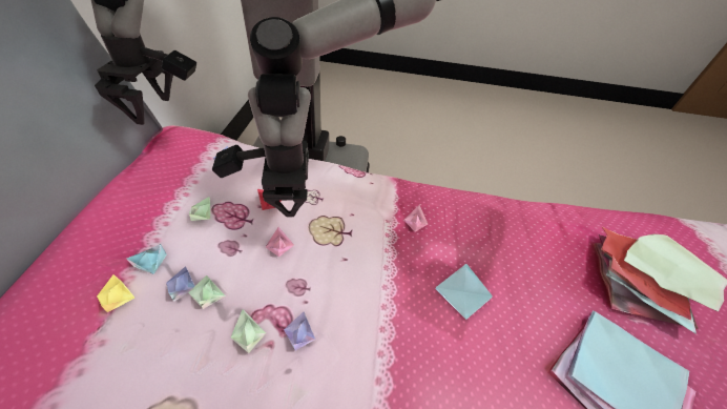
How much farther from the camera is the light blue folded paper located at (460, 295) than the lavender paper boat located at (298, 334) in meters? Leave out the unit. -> 0.09
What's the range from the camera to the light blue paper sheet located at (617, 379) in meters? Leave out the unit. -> 0.51
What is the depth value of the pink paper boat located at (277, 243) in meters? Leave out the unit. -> 0.61
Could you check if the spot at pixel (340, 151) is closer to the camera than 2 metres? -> Yes.
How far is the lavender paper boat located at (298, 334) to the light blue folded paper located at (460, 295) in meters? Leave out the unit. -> 0.29
